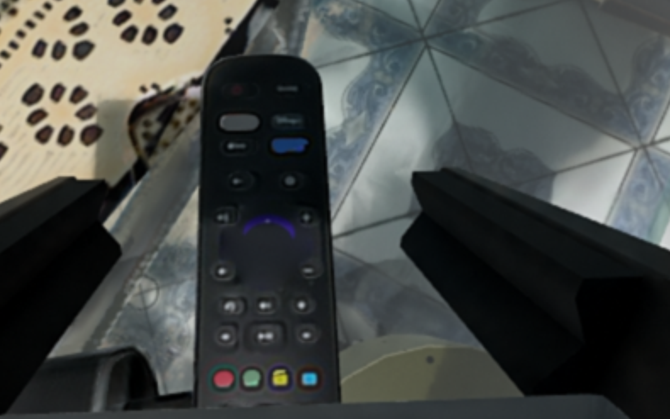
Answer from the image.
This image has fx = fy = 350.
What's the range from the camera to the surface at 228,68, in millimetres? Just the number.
140
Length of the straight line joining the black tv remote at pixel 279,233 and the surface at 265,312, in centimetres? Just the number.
2.9
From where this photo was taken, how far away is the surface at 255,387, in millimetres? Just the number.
109
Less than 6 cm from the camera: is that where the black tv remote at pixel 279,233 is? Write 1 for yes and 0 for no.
0
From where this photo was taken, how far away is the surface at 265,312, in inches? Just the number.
4.6
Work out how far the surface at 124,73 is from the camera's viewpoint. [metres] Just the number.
0.145
